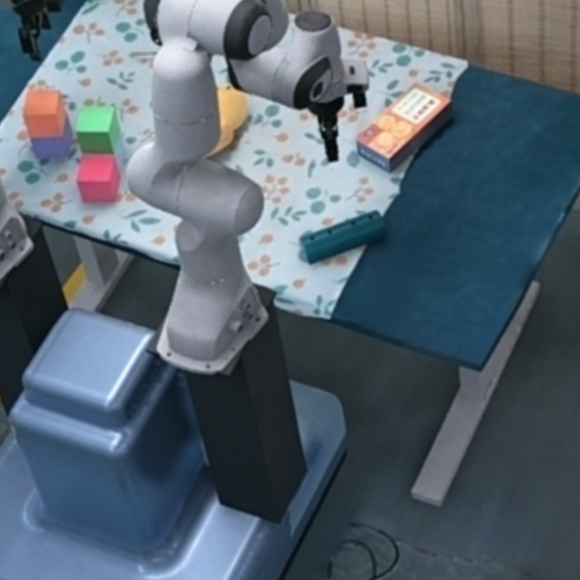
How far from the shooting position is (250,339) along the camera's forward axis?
11.572ft

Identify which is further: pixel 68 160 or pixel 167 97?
pixel 68 160

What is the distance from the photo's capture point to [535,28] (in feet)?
14.092

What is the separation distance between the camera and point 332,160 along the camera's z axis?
370.6 centimetres

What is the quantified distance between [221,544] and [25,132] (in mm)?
982

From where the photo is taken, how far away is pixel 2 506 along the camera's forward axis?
4.135 m

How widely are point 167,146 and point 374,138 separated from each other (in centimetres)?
89.3

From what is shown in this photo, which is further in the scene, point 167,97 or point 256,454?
point 256,454

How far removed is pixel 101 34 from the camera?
14.270ft

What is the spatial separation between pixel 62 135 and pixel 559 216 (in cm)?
105.7

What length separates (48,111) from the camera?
402.5 cm

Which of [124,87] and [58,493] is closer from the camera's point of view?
[58,493]

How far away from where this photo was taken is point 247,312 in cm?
351.7

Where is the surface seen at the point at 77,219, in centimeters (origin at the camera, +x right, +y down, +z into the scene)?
(-44.0, -14.6, 401.9)

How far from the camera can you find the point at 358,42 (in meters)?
4.244

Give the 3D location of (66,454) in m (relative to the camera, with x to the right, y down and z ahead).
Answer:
(-0.436, 0.321, 3.791)

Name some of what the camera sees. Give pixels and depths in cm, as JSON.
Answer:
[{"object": "purple cube", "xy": [56, 142], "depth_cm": 409.2}, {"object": "green cube", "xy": [99, 120], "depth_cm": 399.5}, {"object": "dark teal half-cylinder", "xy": [347, 232], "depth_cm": 386.4}, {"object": "pinkish-red cube", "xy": [107, 179], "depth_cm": 398.5}, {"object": "orange cube", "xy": [37, 120], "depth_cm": 403.7}, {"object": "cookie box", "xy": [423, 111], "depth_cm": 402.8}]

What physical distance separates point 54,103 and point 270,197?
0.494 meters
